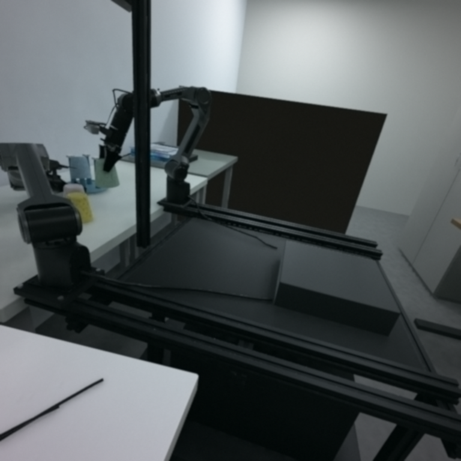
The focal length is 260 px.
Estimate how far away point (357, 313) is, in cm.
58.1
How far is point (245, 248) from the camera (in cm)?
87.0
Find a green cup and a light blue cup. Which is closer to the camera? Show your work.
Green cup: pixel (106, 181), depth ≈ 88.2 cm
Light blue cup: pixel (83, 163), depth ≈ 103.6 cm
Comparison: 88.2 < 103.6
Closer: green cup
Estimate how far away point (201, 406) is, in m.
0.78
